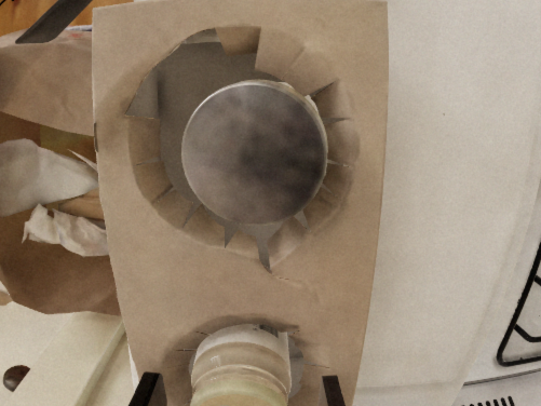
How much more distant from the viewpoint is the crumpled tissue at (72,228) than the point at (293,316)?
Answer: approx. 11 in
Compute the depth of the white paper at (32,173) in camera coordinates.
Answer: approx. 15 in
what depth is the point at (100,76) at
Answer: approx. 4 in
